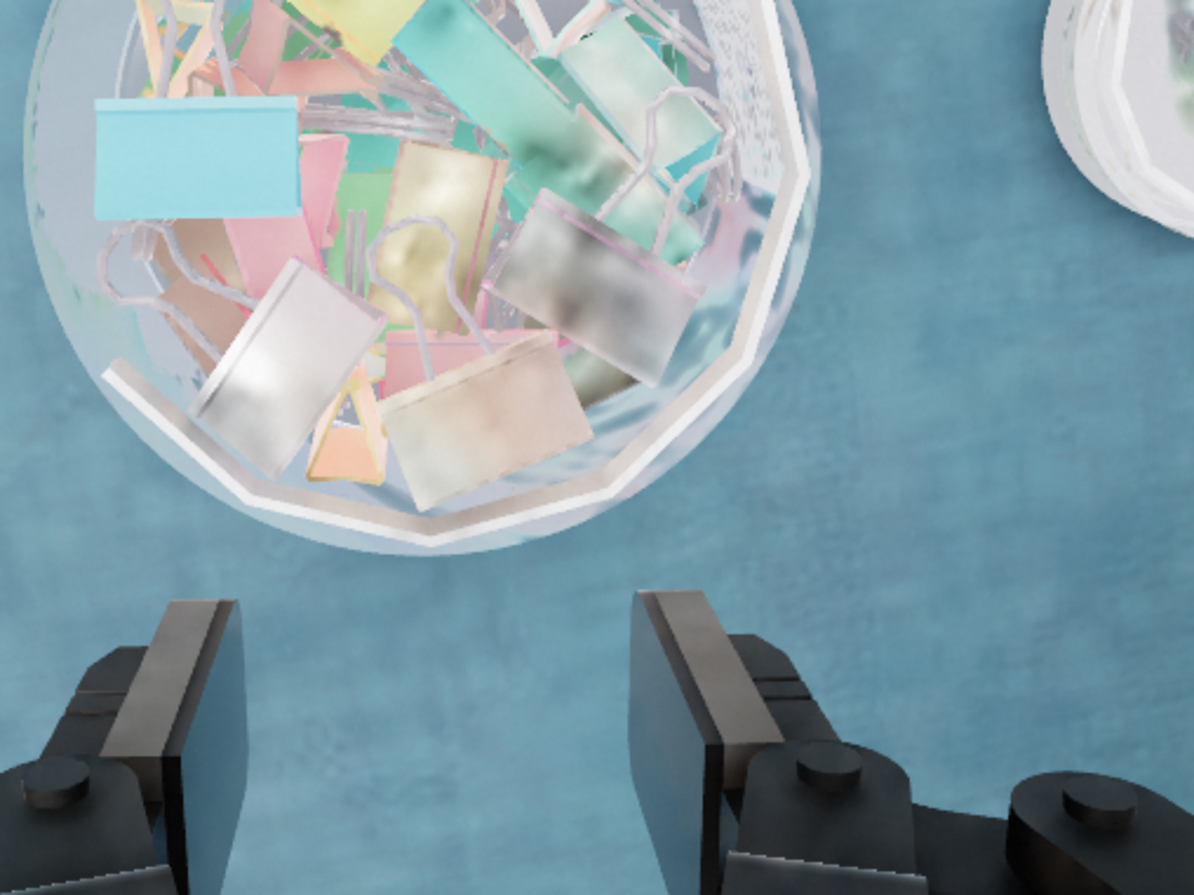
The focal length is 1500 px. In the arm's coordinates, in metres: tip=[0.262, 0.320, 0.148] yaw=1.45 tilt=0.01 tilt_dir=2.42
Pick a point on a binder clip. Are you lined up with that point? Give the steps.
Binder clip: pixel (252, 135)
Spot straight below the gripper: (430, 532)
Error right in the image: about -0.022 m
Error up in the image: about 0.055 m
Image right, in the arm's axes = (cos(yaw), sin(yaw)) = (cos(1.45), sin(1.45)) = (0.121, 0.993)
Image up, in the arm's axes = (-sin(yaw), cos(yaw)) = (-0.993, 0.121)
Move = error right * image right + error up * image up = -0.022 * (0.121, 0.993) + 0.055 * (-0.993, 0.121) = (-0.057, -0.015) m
Goal = tip + move = (0.262, 0.320) + (-0.057, -0.015) = (0.205, 0.305) m
Length of the move = sqrt((-0.057)^2 + (-0.015)^2) = 0.059 m
Lined up (within 0.02 m)? 0.059 >= 0.02, so no
